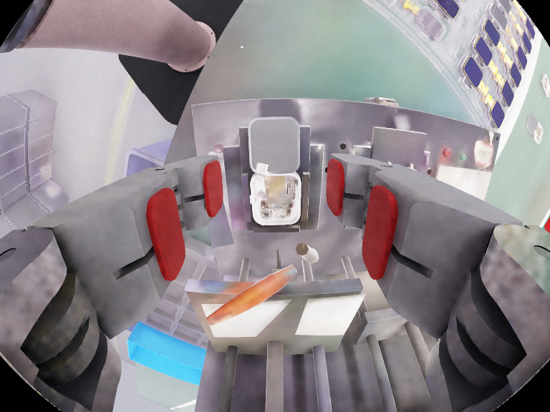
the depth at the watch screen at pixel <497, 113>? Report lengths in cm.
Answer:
18.6 cm.
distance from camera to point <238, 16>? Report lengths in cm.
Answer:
17.1 cm.
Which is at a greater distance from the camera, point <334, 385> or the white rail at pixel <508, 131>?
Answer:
The white rail at pixel <508, 131>.
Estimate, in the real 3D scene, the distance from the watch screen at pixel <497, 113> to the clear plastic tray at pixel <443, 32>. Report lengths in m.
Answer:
0.152 m.
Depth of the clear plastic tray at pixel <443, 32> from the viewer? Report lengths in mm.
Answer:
151 mm.
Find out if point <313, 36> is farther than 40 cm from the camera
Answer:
No.
